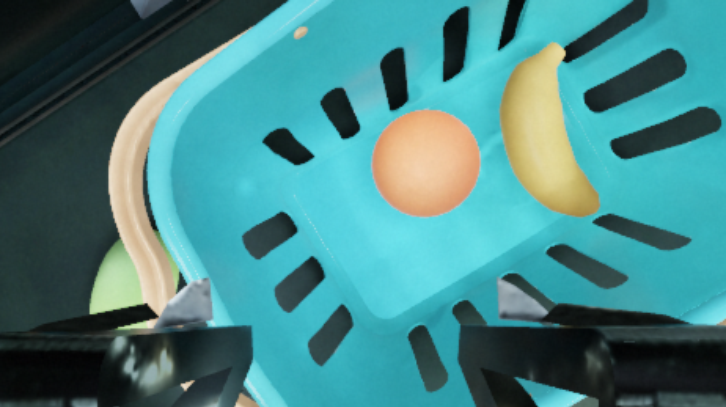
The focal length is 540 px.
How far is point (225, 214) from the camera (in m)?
0.25
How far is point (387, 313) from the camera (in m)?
0.33
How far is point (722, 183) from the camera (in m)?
0.24
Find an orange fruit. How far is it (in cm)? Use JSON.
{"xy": [431, 151], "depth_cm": 27.1}
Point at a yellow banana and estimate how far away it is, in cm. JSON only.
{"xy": [546, 134], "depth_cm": 28.8}
